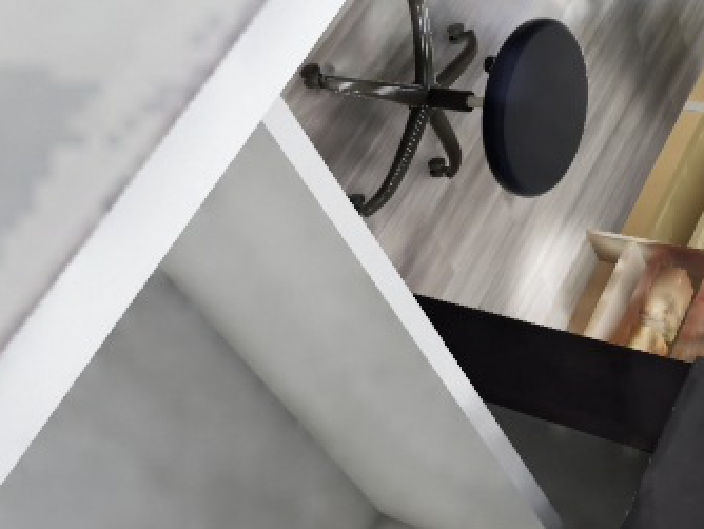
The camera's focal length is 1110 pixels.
Input: For the surface at 55,64 and the surface at 673,485, whose distance to the camera is larger?
a. the surface at 673,485
b. the surface at 55,64
Output: a. the surface at 673,485
Input: How far does the surface at 47,308 lie from the point of view of this shot?
a. 0.83 m
b. 0.08 m
c. 0.18 m
d. 0.38 m
Output: c. 0.18 m
Input: Report the point-to-point distance between the surface at 673,485 and the surface at 116,24.
a. 0.24 m
b. 0.13 m
Output: a. 0.24 m
Input: The surface at 289,159 is how far from the surface at 407,344?
a. 0.08 m
b. 0.06 m
Output: a. 0.08 m
Input: From the camera's viewpoint, is the surface at 116,24 closer in than the surface at 612,369?
a. No
b. Yes
Output: b. Yes
Input: At what distance from the camera does the surface at 289,159 appear?
a. 0.27 m
b. 0.49 m
Output: a. 0.27 m
Input: What depth would a depth sensor at the camera report for the surface at 407,344?
a. 0.15 m
b. 0.33 m
Output: b. 0.33 m
